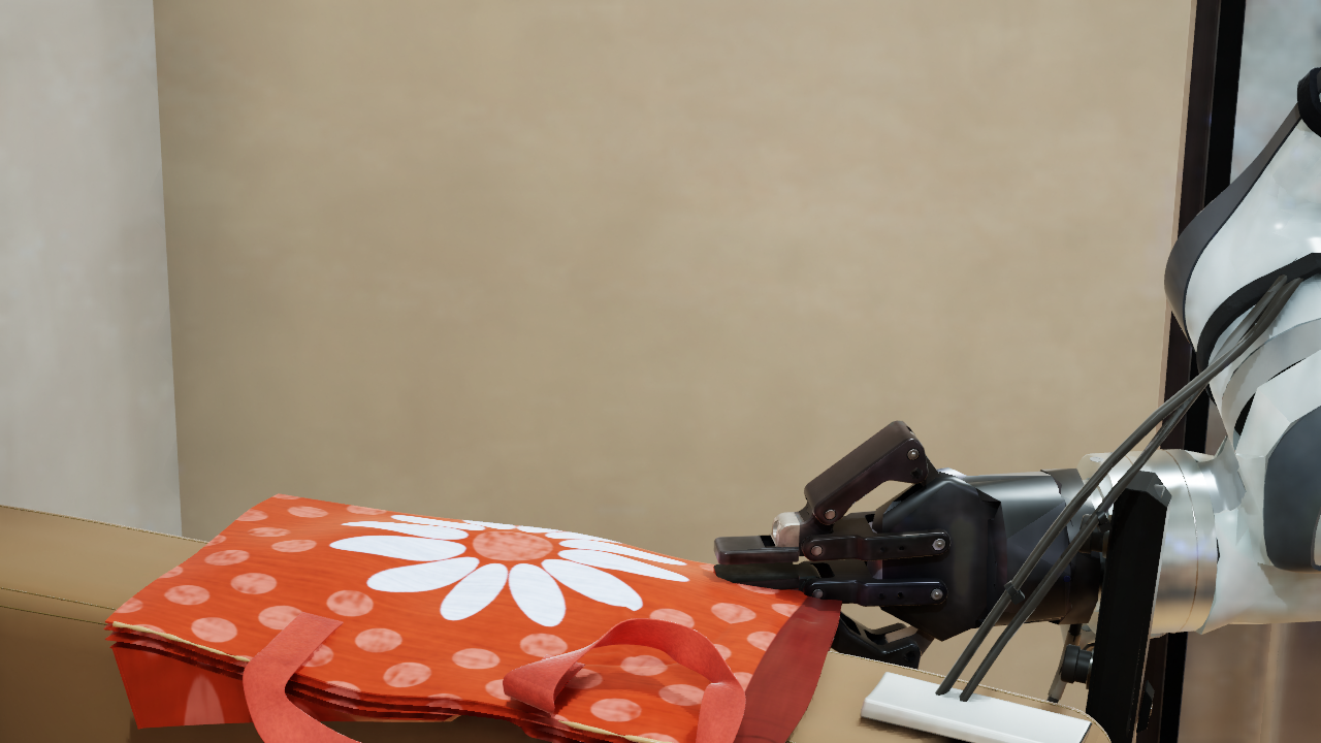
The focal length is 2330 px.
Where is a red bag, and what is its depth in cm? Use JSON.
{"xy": [458, 646], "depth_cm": 99.9}
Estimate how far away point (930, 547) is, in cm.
109.1
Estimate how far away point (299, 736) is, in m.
0.954
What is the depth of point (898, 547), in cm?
108.9
